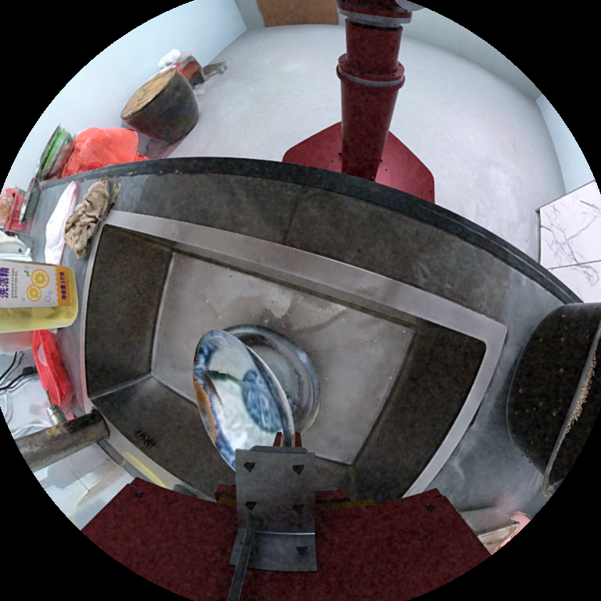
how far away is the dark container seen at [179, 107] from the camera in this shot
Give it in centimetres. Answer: 87.2
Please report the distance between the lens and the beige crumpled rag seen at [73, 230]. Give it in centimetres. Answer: 22.0
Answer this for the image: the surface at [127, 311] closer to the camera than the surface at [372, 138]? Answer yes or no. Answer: Yes.
